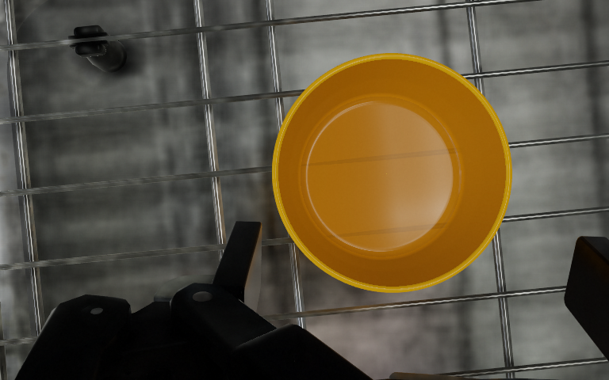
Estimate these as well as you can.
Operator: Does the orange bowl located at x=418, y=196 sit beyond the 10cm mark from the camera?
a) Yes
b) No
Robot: a)
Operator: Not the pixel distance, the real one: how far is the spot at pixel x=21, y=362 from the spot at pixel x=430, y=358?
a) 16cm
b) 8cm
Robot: a)
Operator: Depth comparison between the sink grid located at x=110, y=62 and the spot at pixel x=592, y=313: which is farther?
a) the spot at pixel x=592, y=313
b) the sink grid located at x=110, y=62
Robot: b)
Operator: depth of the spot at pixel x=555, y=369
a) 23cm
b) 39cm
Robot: a)
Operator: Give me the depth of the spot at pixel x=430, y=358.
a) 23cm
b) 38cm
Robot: a)
